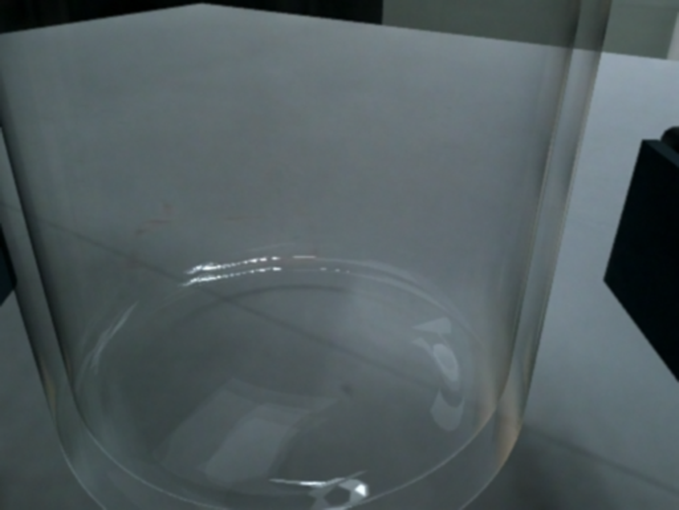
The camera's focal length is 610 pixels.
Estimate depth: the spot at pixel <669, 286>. Roughly 2.7 in
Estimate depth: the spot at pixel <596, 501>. Roughly 3.3 in
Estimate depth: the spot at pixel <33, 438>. Roughly 3.6 in
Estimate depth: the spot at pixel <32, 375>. Roughly 4.1 in
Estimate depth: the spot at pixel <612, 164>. Roughly 7.6 in
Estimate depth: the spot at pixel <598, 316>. Roughly 4.8 in
